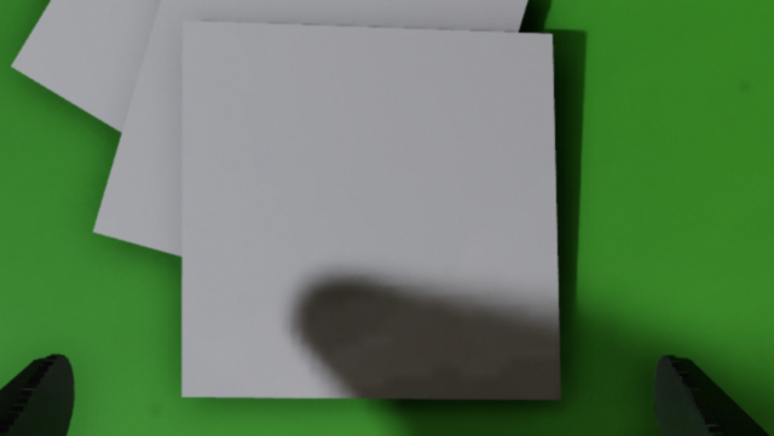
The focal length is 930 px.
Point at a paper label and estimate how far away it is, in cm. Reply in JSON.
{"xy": [346, 242], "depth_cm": 12.2}
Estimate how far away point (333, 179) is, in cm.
12.2
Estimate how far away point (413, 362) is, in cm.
12.1
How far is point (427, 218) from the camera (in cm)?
12.2
